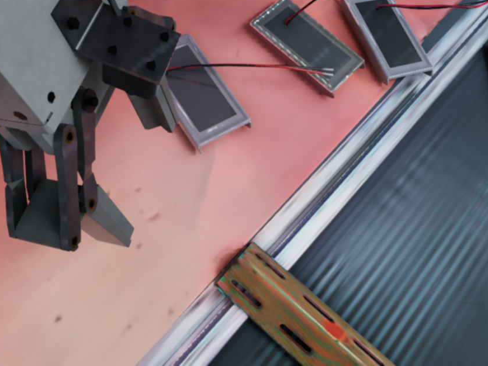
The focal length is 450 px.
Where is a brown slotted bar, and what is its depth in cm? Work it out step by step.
Position in the image: (283, 299)
Edges: (284, 349), (324, 302)
Size in the image = sqrt((324 - 284)^2 + (349 - 302)^2) = 62 px
Physical size: about 5.0 cm
Depth = focal length * physical size / size in the image = 450 * 5.0 / 62 = 36.3 cm
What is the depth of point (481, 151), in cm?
46.1
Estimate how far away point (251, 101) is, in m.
0.434
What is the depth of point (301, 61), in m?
0.445
